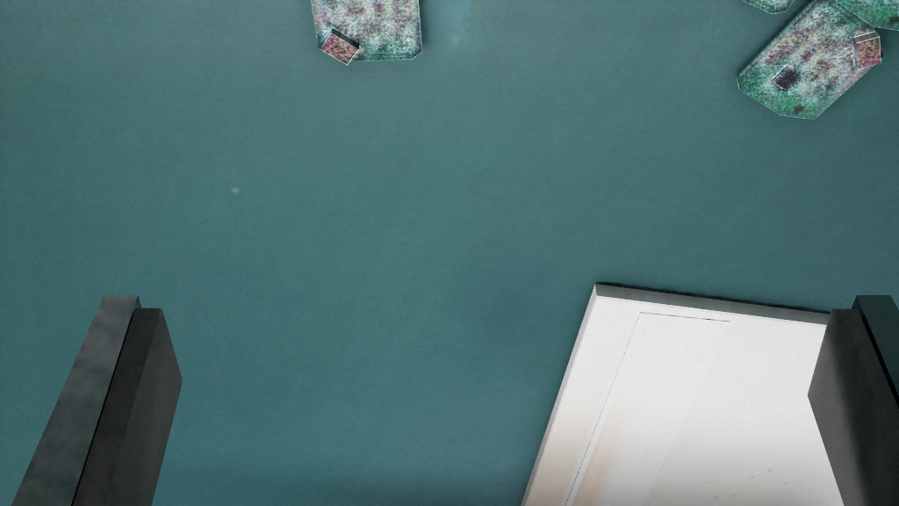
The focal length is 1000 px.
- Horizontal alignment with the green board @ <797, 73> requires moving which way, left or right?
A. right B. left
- A
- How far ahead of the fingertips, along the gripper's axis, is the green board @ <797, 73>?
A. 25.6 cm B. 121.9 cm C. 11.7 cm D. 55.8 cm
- C
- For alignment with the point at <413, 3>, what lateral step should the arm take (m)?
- Left by 0.014 m.
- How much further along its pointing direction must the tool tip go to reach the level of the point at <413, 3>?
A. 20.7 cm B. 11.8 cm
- B
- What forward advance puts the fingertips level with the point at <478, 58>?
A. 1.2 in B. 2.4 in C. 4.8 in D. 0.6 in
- C
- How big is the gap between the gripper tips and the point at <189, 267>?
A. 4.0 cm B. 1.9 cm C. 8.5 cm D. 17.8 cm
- D
